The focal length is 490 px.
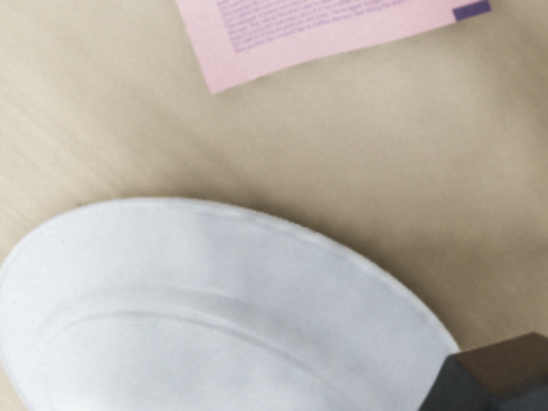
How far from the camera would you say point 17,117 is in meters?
0.122

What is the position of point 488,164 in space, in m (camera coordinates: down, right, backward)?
(-0.009, 0.047, -0.102)

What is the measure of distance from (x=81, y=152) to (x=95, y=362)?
0.069 meters

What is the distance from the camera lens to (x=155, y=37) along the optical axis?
0.104 metres

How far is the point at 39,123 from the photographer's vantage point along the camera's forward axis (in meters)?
0.122

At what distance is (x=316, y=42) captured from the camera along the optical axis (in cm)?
9.5

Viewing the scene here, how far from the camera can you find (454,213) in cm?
10.9

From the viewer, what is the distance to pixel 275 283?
12.2 cm

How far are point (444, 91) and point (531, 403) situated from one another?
0.063 m

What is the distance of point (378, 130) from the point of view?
104 mm

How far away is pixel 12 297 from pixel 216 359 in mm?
81

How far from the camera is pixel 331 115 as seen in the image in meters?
0.105

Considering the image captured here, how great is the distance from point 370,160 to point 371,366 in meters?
0.055

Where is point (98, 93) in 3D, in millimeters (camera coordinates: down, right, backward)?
(-28, -42, -114)

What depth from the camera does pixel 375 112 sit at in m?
0.102

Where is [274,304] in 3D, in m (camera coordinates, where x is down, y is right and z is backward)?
(0.025, 0.000, -0.123)

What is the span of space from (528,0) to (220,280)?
9.6 centimetres

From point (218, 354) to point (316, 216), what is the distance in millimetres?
46
